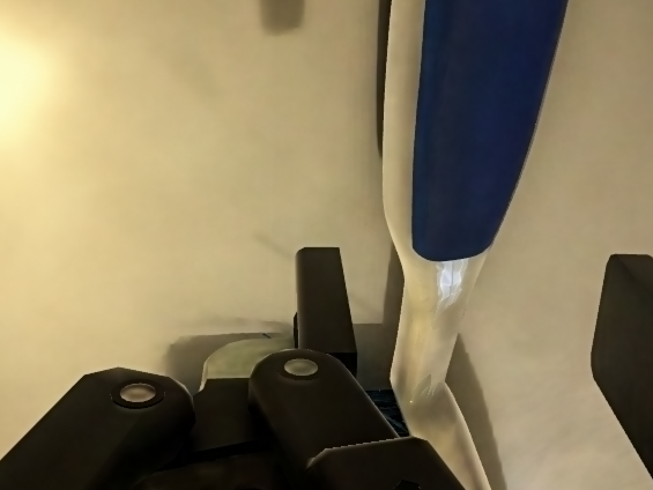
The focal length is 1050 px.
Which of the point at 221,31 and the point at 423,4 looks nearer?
the point at 423,4

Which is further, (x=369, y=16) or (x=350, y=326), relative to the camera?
(x=369, y=16)

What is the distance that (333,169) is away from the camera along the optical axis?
0.684 feet

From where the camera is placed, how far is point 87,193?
19.7 cm

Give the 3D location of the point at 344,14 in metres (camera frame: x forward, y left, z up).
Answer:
(0.185, -0.003, 0.040)

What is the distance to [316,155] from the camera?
205 millimetres

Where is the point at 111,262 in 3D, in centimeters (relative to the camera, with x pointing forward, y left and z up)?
(21.0, 4.3, -0.4)

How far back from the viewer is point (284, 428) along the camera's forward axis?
10.8cm

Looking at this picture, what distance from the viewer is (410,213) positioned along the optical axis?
0.615 feet

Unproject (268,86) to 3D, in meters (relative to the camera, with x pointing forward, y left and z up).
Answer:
(0.191, 0.010, 0.029)

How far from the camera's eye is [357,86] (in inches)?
7.73

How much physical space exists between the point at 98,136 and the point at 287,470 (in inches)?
3.94

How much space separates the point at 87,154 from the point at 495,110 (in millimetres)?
74

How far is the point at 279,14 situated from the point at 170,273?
62 millimetres

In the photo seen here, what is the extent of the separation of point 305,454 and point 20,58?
3.98 inches

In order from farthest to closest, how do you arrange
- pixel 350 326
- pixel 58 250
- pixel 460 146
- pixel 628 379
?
pixel 58 250, pixel 460 146, pixel 628 379, pixel 350 326

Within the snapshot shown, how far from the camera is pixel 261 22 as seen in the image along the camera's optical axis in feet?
0.597

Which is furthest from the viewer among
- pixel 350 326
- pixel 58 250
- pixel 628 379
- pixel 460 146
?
pixel 58 250

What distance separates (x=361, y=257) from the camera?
8.94 inches

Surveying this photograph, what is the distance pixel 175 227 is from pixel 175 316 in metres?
0.025

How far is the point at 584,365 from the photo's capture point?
0.275 m

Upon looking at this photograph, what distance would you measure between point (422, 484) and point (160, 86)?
11.2 centimetres
